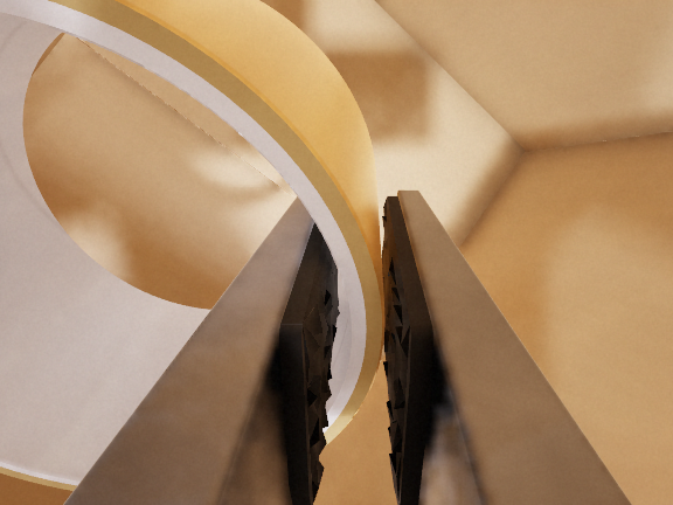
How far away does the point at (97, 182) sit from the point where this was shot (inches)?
8.5
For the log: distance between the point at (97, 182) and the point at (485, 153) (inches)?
8.6
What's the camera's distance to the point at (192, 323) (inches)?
4.7
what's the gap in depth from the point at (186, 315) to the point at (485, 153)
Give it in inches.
5.5
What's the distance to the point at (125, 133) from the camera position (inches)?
8.5
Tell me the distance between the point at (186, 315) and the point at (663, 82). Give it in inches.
7.6
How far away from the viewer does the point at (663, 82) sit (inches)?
6.1
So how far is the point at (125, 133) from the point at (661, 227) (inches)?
9.6
